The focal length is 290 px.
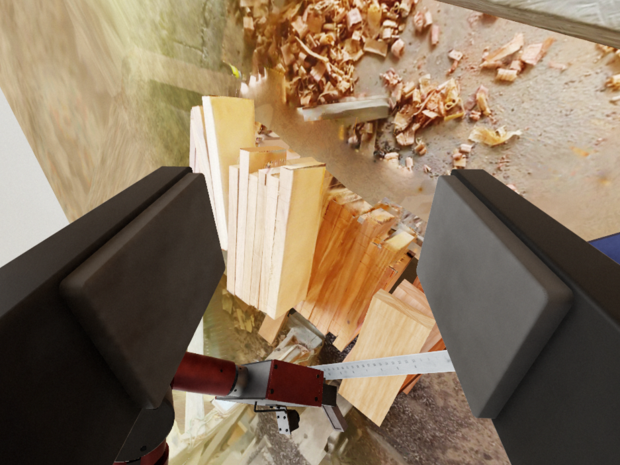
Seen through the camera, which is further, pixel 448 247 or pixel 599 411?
pixel 448 247

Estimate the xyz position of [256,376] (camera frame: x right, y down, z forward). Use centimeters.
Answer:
(-6.8, 18.4, 36.4)

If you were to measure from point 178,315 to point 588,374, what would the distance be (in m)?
0.057

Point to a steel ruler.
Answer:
(337,372)

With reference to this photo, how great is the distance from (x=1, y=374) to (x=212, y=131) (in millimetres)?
455

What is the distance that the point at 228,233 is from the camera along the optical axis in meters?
0.484

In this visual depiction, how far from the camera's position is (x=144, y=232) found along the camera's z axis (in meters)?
0.043

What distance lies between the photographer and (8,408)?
0.090ft

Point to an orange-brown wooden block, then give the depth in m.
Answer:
(333, 279), 0.466 m

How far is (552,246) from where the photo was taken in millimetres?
35

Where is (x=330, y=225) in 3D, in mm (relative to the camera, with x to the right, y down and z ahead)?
(32, -10, 445)

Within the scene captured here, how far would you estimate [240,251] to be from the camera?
18.78 inches

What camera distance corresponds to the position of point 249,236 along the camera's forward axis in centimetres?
45.3

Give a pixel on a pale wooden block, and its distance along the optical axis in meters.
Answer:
[266,176], 0.394 meters

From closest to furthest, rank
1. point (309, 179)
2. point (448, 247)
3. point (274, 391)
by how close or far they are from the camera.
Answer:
point (448, 247) → point (274, 391) → point (309, 179)

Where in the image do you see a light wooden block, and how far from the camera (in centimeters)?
[385,329], 34.8 centimeters

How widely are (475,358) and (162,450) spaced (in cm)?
36.6

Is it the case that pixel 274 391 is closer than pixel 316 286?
Yes

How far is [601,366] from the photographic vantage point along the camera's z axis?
0.026 metres

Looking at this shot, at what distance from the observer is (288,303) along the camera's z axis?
481 mm

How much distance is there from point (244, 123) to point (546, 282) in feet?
1.627
